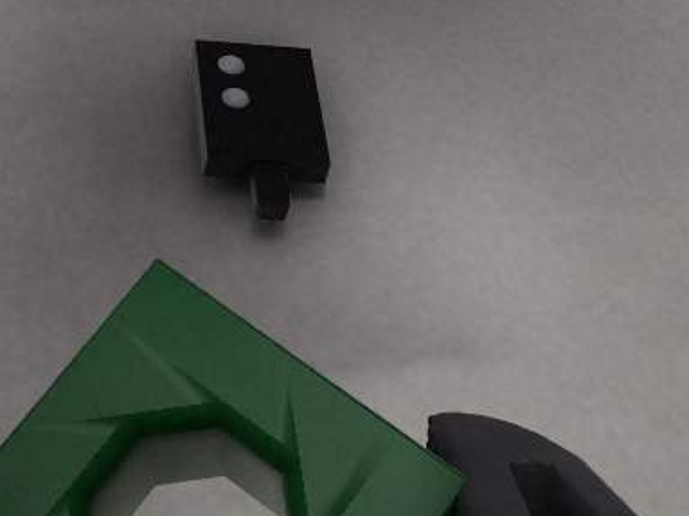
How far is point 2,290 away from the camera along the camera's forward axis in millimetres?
360

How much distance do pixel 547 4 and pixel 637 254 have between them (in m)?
0.095

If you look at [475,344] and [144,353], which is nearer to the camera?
[144,353]

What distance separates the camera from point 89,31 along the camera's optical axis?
1.390 feet

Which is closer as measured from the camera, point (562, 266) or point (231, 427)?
point (231, 427)

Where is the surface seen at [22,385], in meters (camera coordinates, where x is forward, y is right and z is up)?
(0.344, -0.068, -0.027)

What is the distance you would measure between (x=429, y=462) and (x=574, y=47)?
1.250ft

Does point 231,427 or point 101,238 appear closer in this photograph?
point 231,427

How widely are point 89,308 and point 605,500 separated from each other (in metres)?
0.284

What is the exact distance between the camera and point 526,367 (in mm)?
377

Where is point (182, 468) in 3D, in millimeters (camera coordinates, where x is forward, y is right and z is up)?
(99, -10, -13)

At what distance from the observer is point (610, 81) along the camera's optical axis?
0.453 meters

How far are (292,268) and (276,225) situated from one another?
0.045 feet

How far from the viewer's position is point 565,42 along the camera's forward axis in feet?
1.510

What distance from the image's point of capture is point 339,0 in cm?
45.2

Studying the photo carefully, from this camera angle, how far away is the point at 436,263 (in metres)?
0.394

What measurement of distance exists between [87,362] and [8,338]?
26.7 cm

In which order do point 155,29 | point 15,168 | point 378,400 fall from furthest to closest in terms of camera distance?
point 155,29 → point 15,168 → point 378,400

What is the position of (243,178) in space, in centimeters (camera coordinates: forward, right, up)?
(38.8, -2.4, 1.9)

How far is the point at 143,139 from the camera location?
1.318ft

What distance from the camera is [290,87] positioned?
15.89 inches

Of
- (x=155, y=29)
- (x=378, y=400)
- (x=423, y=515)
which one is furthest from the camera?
(x=155, y=29)

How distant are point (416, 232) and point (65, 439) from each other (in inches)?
12.29
